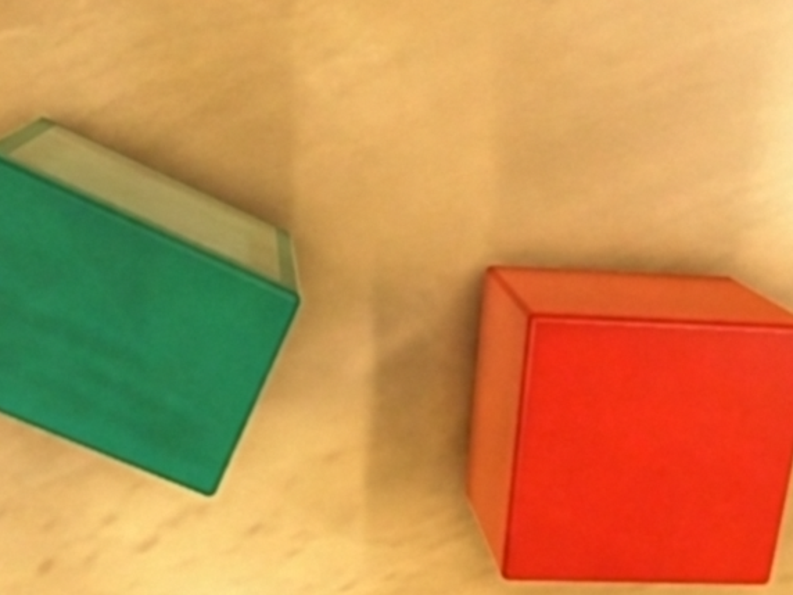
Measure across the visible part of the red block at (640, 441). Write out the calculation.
Real size ~ 4.3 cm
Edges: (634, 582), (649, 273)
Apparent size = sqrt((649 - 634)**2 + (582 - 273)**2) = 309 px
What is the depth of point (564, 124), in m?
0.16
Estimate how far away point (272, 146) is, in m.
0.16
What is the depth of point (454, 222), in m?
0.16
